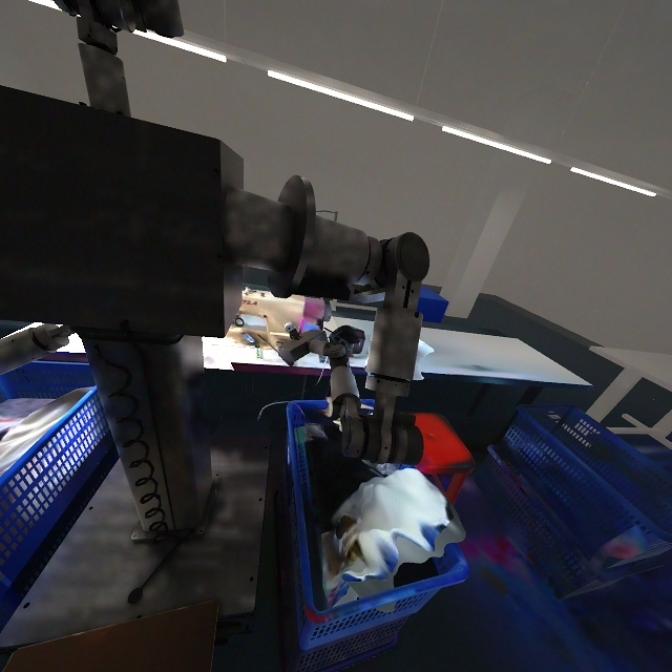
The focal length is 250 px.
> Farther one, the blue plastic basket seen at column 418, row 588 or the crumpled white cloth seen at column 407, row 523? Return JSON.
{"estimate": "crumpled white cloth"}
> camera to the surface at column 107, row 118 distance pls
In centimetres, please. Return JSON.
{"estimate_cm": 28.4}
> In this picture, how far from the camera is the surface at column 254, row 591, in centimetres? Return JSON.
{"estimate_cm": 63.6}
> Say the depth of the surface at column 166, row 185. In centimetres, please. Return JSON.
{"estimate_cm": 32.1}
